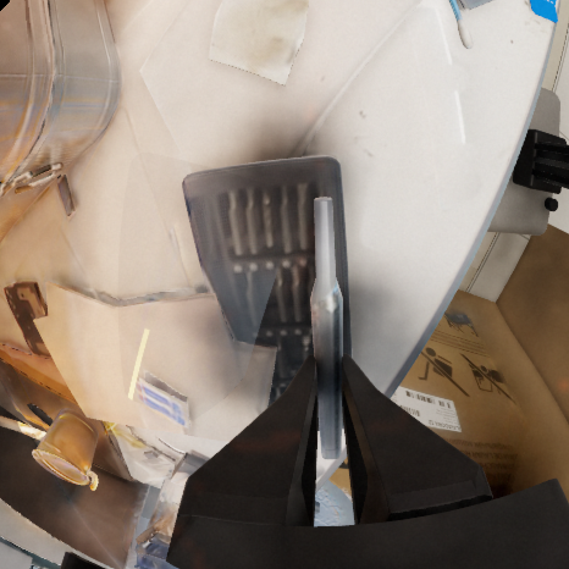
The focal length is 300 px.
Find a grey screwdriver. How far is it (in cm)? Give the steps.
Location: (327, 296)
Edge pixels: (312, 327), (343, 327)
Size in the image = 343 - 312 = 31 px
Real size ~ 1.0 cm
Distance from the camera = focal length * real size / size in the image = 300 * 1.0 / 31 = 9.7 cm
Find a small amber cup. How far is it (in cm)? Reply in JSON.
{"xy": [61, 445], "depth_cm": 16.0}
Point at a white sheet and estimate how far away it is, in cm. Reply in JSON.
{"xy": [227, 127], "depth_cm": 10.6}
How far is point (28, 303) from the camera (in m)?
0.142
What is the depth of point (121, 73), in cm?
8.7
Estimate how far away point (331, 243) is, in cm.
8.7
